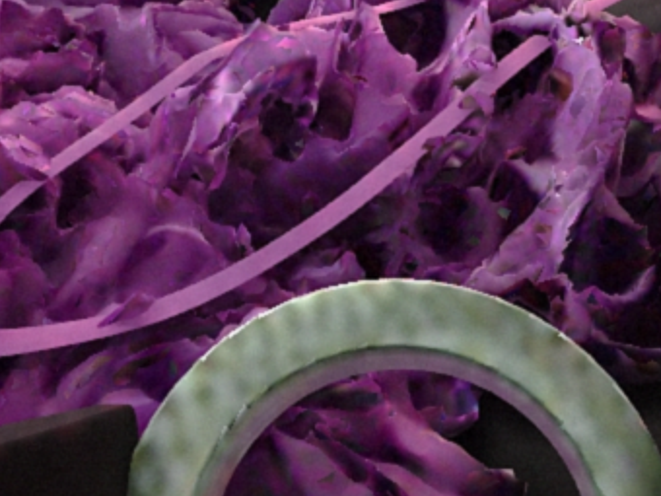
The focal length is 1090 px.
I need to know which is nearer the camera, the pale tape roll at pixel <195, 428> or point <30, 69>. The pale tape roll at pixel <195, 428>
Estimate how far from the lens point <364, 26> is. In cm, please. 32.0 centimetres
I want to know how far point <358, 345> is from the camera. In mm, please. 91 millimetres
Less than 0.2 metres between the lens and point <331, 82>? Nope
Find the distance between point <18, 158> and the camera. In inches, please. 11.1 inches
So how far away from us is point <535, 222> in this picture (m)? 0.253 metres
